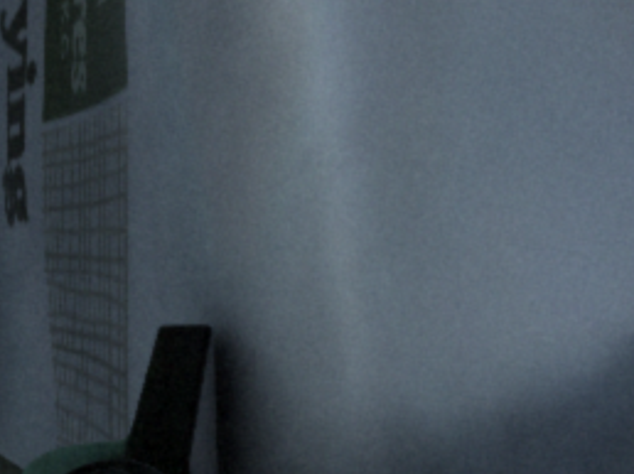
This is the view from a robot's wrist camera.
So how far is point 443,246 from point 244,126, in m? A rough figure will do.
Approximately 0.03 m
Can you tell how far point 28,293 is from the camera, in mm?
Approximately 290 mm
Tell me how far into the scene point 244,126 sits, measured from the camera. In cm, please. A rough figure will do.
Approximately 15 cm
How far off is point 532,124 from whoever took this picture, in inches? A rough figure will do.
Approximately 7 in
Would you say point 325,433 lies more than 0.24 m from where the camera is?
No
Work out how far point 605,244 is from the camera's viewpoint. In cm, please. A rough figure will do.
Approximately 17 cm
